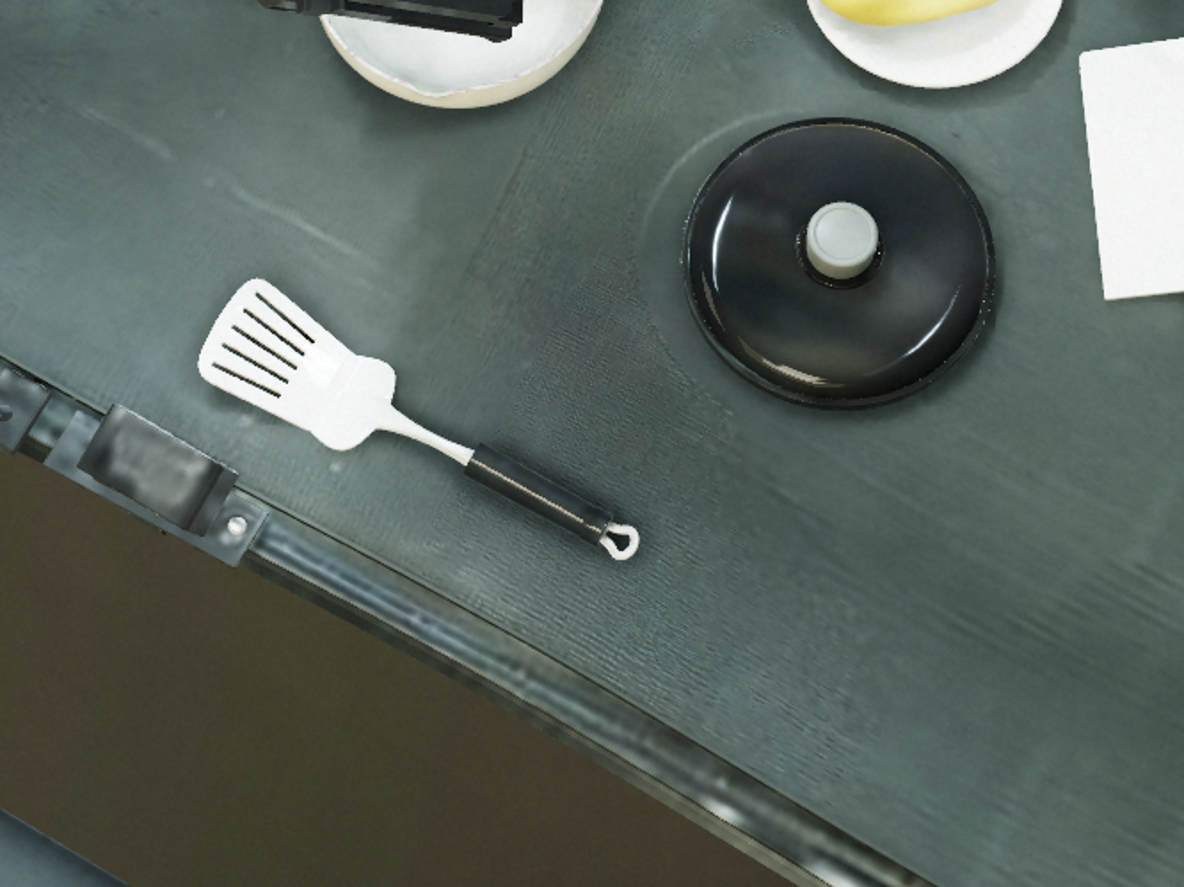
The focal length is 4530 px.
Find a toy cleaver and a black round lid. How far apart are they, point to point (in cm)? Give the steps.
Toy cleaver: at (1165, 153), depth ≈ 171.7 cm
Black round lid: at (859, 290), depth ≈ 168.4 cm
Offset in the image plane ≈ 13.0 cm
Depth offset = 171.7 − 168.4 = 3.3 cm
Distance = √(offset in the image plane² + depth offset²) = √(13.0² + 3.3²) = 13.4 cm
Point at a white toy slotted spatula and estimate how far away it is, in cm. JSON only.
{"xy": [360, 406], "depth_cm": 167.9}
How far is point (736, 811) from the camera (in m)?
1.623
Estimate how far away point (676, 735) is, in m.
1.634
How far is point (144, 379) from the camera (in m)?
1.689
